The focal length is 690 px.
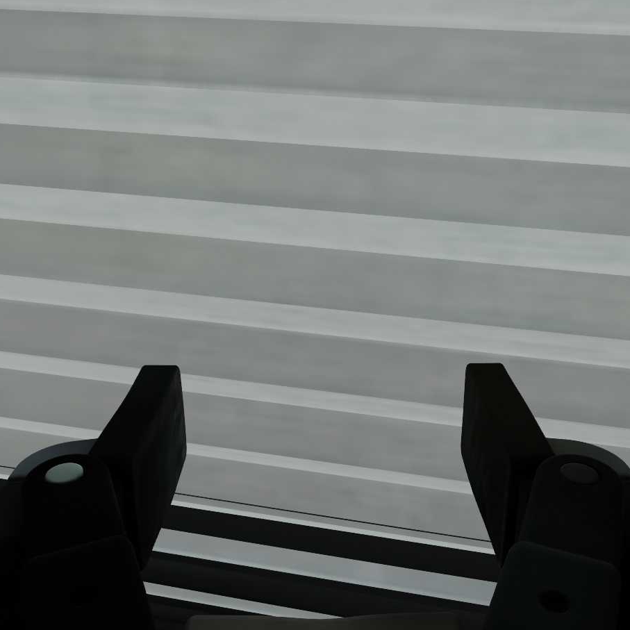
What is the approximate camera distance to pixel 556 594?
70 mm

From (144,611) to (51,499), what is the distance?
0.030 meters

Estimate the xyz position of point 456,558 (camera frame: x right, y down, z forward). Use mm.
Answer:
(58, 100, 284)

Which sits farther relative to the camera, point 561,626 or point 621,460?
point 621,460

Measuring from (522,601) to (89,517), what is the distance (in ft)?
0.172

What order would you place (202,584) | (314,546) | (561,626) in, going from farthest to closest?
(202,584) > (314,546) > (561,626)

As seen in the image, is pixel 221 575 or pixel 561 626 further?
pixel 221 575

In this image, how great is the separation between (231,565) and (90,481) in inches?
9.03

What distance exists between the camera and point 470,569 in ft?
0.924

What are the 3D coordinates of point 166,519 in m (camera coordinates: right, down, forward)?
(-0.065, 0.089, 0.303)

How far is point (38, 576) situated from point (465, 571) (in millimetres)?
240

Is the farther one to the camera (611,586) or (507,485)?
(507,485)

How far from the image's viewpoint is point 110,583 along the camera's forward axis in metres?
0.071

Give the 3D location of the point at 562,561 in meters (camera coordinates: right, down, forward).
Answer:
(0.027, 0.027, 0.074)

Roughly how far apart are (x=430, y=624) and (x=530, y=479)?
0.039m

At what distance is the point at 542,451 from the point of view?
0.349ft

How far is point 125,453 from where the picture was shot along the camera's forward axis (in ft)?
0.349

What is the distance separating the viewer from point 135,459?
10.8cm

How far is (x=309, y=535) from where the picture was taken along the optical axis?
294 millimetres

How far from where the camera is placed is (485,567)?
0.281 m

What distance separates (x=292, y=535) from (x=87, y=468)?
0.691 ft

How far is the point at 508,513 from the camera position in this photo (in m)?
0.108

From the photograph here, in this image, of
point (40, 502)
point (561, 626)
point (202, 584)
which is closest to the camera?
point (561, 626)
